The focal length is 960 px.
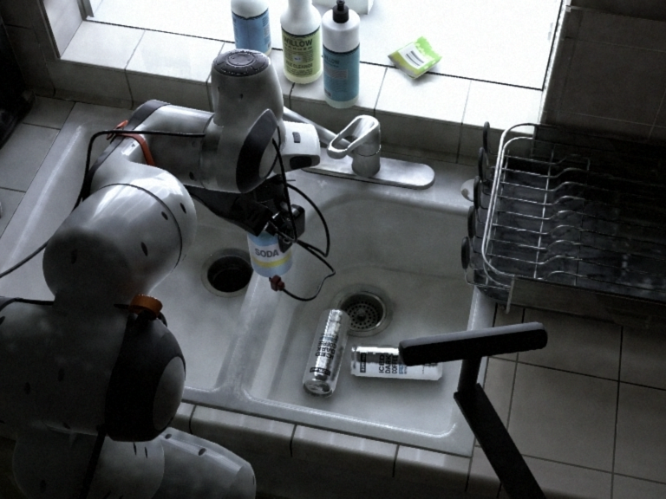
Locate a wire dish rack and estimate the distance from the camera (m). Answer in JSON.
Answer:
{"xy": [530, 258], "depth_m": 1.566}

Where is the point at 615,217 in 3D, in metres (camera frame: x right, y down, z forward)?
(0.479, -0.055, 1.613)

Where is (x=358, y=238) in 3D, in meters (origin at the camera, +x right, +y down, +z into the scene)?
(0.047, -0.020, 1.765)

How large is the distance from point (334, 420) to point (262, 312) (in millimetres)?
227

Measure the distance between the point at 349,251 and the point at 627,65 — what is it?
606 mm

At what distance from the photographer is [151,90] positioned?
1.767 m

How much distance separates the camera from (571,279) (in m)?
1.542

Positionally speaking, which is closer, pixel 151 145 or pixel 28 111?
pixel 151 145

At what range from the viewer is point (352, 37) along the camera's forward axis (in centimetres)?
154.4

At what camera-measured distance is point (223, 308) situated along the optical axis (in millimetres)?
1834

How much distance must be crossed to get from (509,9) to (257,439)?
3.141ft

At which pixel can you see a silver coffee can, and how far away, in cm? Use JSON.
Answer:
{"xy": [335, 320], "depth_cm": 168.8}

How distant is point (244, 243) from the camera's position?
6.313ft

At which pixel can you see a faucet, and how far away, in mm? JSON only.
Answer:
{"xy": [368, 166], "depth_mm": 1660}

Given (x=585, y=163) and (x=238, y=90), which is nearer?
(x=238, y=90)

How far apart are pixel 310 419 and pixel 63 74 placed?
2.714 ft

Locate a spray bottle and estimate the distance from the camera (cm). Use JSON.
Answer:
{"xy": [298, 29], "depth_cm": 160.6}

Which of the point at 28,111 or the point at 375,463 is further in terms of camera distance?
the point at 28,111

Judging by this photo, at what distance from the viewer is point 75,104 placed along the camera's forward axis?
1814mm

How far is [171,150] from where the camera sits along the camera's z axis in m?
1.164

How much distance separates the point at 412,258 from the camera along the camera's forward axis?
1.786 metres

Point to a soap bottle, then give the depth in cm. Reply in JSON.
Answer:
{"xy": [338, 88], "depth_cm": 162.7}
